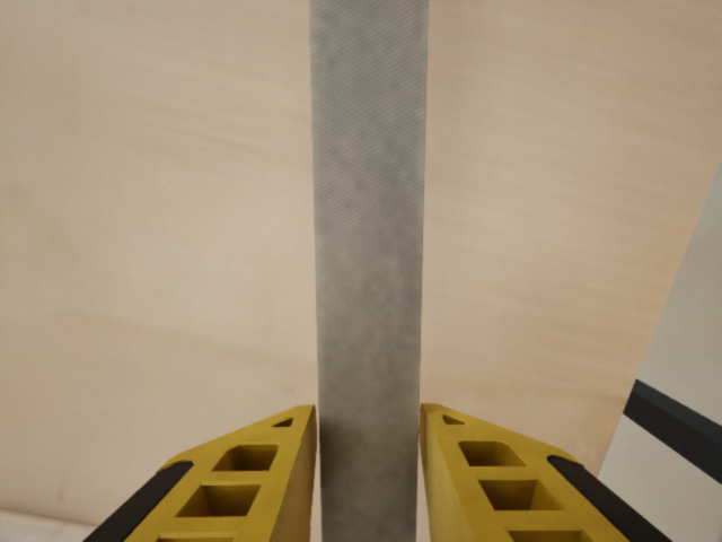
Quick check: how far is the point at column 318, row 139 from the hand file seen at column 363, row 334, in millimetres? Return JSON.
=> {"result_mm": 48}
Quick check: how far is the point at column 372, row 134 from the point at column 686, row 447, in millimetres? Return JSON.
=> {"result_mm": 557}
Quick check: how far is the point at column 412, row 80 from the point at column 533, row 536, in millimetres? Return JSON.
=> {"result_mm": 85}
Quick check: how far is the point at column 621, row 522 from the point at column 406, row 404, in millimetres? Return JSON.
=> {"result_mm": 43}
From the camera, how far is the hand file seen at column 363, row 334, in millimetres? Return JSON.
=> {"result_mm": 76}
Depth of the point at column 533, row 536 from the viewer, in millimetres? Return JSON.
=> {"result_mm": 44}
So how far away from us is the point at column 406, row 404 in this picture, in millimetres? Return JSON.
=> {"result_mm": 79}
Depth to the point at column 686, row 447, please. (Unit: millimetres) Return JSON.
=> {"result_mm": 376}
